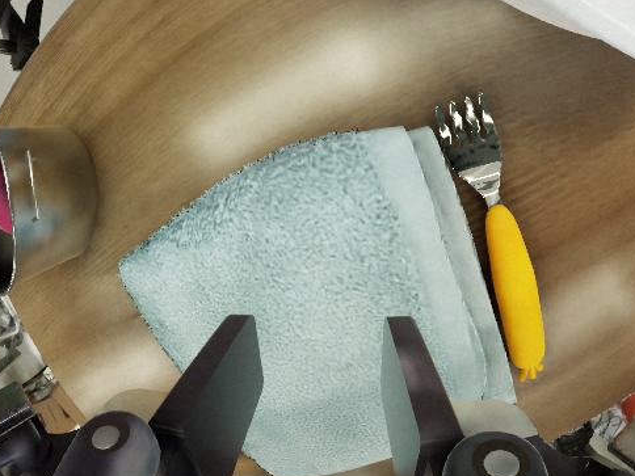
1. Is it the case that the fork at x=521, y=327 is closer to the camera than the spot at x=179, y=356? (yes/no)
Yes
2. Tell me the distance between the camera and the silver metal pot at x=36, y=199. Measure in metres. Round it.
~0.10 meters
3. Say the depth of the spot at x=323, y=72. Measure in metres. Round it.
~0.13 meters
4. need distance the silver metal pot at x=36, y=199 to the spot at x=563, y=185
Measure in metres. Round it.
~0.24 meters
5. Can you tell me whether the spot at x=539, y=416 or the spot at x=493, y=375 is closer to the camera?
The spot at x=493, y=375
